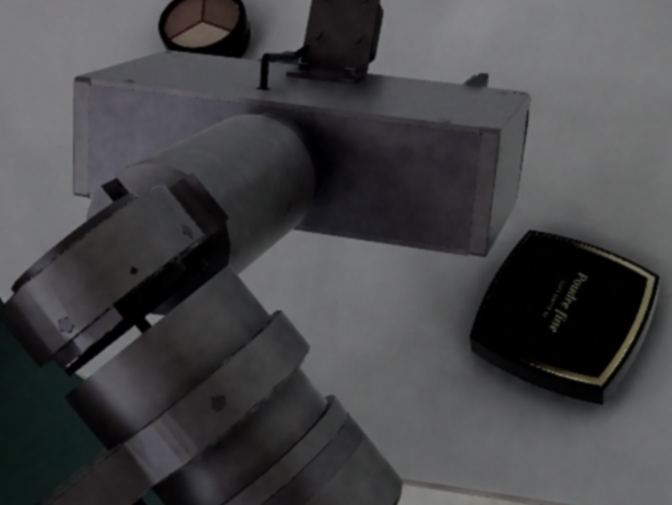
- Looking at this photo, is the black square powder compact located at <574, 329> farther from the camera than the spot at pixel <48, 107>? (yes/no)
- no
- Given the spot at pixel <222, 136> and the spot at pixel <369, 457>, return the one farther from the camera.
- the spot at pixel <222, 136>
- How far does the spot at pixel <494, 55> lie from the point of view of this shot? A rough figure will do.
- 0.65m
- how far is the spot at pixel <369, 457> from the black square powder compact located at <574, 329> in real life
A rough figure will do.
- 0.25m
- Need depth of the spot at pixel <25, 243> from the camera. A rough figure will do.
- 0.63m
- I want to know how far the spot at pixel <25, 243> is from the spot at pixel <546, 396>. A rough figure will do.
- 0.28m
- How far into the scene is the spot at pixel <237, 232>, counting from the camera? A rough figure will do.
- 0.32m
